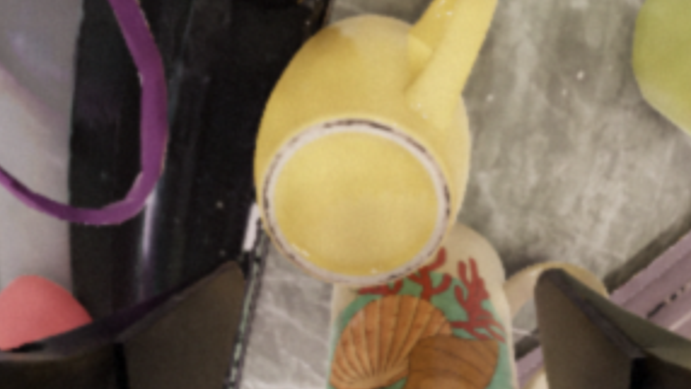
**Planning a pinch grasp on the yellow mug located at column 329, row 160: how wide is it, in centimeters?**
7 centimeters.

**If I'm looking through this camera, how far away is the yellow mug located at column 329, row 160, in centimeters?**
15 centimeters.

